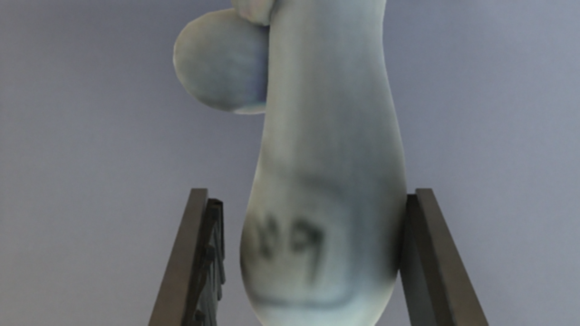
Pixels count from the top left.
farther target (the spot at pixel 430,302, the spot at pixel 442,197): the spot at pixel 442,197
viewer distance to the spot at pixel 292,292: 0.13 metres
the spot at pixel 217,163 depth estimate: 0.19 metres
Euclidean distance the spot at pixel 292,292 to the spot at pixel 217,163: 0.07 metres
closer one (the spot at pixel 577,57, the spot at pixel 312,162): the spot at pixel 312,162
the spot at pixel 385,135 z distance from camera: 0.13 metres
